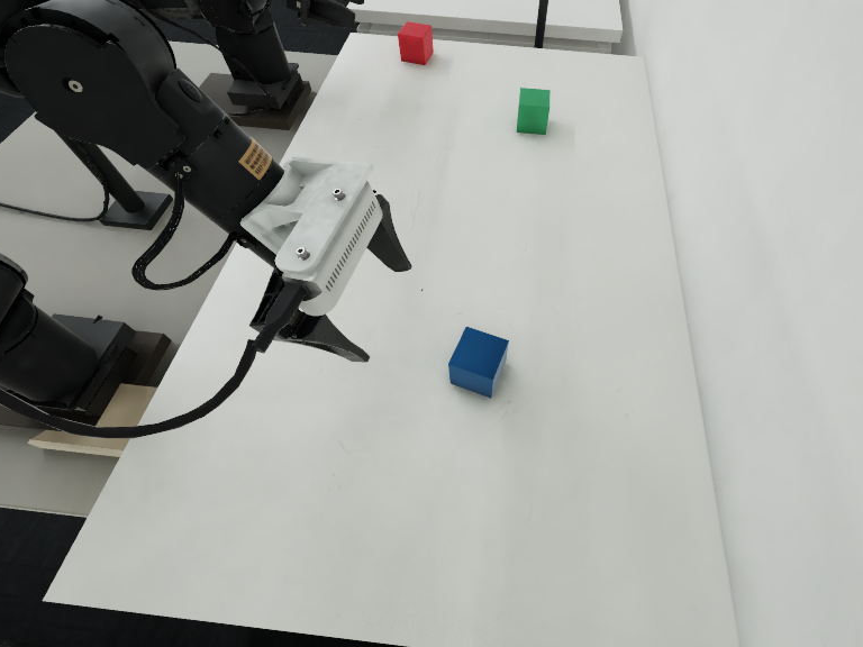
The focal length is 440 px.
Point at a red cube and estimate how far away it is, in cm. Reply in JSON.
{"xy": [421, 40], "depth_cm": 81.6}
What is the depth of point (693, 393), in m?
0.504
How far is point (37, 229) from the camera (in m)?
0.658
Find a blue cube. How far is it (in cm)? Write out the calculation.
Pixel: (471, 358)
Opposite edges: (467, 389), (487, 333)
Apparent span = sqrt((487 - 467)**2 + (389 - 333)**2) = 59 px
Real span ~ 6.7 cm
Distance = focal length * real span / apparent span = 440 * 6.7 / 59 = 50.0 cm
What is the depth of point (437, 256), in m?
0.601
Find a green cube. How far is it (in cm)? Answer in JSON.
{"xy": [538, 98], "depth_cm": 71.9}
